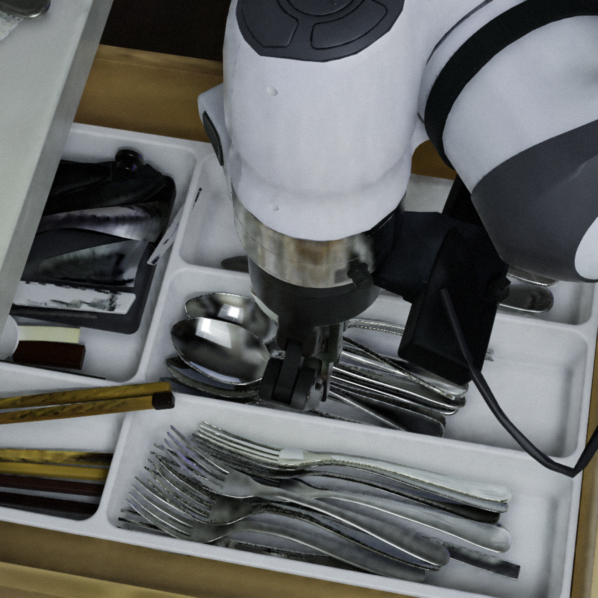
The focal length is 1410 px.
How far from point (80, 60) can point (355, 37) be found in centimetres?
34.3

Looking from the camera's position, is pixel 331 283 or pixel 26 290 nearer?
pixel 331 283

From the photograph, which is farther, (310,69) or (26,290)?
(26,290)

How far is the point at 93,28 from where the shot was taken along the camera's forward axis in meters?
0.879

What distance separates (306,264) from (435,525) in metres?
0.241

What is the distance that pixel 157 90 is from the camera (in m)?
0.974

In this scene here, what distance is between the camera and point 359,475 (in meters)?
0.886

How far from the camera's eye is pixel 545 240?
59.0cm

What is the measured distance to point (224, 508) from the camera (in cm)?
86.6

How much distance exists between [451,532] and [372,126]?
0.337 meters

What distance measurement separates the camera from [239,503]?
0.867 meters

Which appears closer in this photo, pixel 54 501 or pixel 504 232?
pixel 504 232

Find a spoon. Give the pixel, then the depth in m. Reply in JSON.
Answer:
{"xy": [223, 361], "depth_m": 0.904}

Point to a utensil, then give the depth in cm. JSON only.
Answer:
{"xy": [406, 544], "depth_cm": 84.7}

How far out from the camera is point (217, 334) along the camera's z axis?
0.908 m

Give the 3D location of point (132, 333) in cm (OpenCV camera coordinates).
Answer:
(-11.0, 2.3, 93.0)

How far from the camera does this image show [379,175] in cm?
63.1

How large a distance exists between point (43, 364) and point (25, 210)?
15.2 centimetres

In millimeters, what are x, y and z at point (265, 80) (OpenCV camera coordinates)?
(-14, -90, 578)
